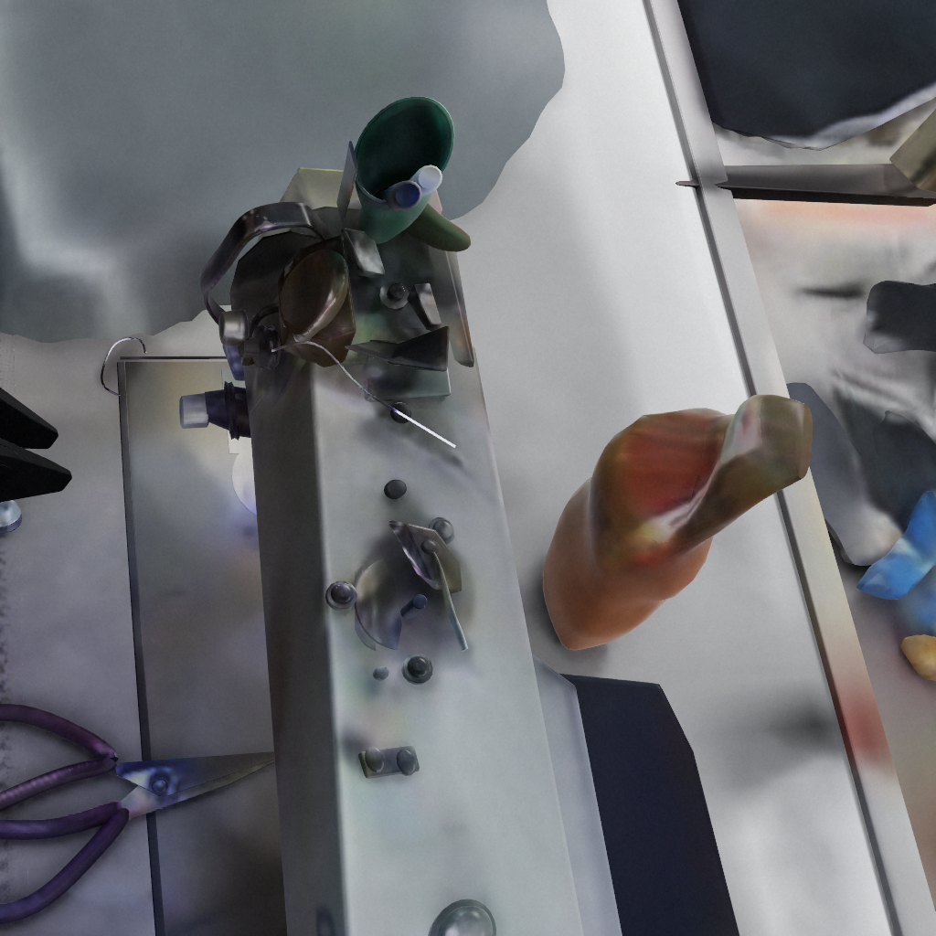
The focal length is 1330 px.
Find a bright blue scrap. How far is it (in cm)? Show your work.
Position in the image: (910, 558)
Opposite edges: (896, 541), (932, 567)
Size in the image = √((932 - 896)² + (567 - 541)²) = 44 px
True size ≈ 3.2 cm
Depth = focal length × true size / size in the image = 1330 × 3.2 / 44 = 96.7 cm
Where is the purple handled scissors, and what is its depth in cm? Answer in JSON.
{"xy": [167, 782], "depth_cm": 67.4}
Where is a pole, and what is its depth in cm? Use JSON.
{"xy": [787, 182], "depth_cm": 100.6}
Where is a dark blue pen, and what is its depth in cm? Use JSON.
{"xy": [410, 196], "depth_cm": 43.8}
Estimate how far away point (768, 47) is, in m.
1.080
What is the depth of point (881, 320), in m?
1.025
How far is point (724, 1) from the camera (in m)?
1.090
